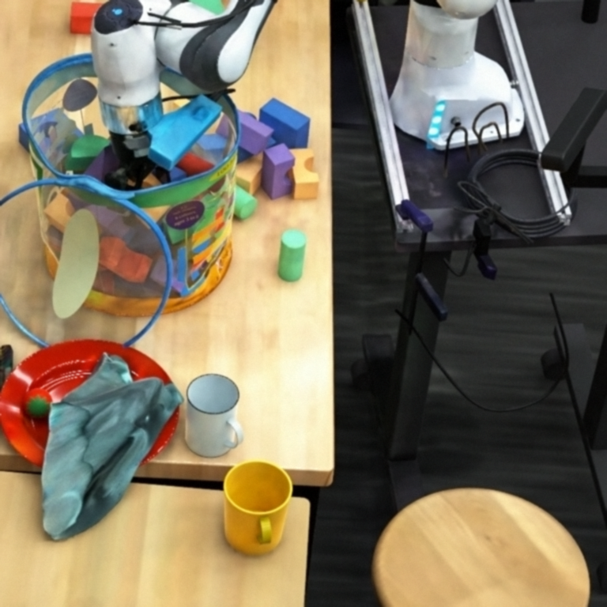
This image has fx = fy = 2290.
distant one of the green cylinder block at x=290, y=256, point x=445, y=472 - Point x=445, y=472.
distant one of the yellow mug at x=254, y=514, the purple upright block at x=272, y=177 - The purple upright block.
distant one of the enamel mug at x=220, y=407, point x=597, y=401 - Point x=597, y=401.
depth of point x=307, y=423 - 3.26 m.
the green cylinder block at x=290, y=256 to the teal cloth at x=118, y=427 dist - 0.44 m.
